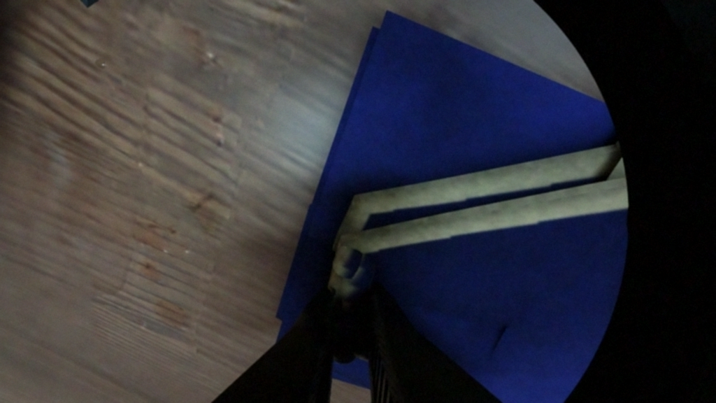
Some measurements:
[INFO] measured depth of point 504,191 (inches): 3.2
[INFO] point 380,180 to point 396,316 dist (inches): 1.8
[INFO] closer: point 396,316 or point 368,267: point 396,316
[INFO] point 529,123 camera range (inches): 3.0
